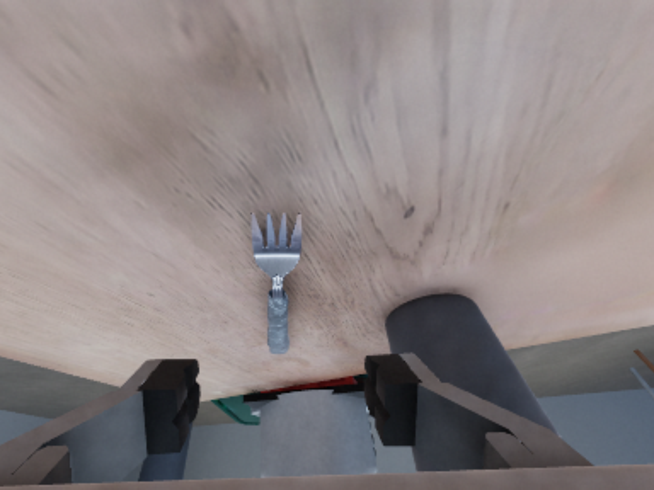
range delta the spot at (591, 196) minus the spot at (235, 184): 0.037 m
distance from camera to the fork near (278, 256): 0.147 m
the spot at (331, 417) observed depth: 0.334 m
camera range to the spot at (171, 257): 0.140 m
greater camera distance (the spot at (206, 364), the spot at (629, 273)): the spot at (206, 364)
the spot at (544, 259) depth estimate: 0.187 m
the fork near (278, 256) to the spot at (544, 259) dist: 0.164 m
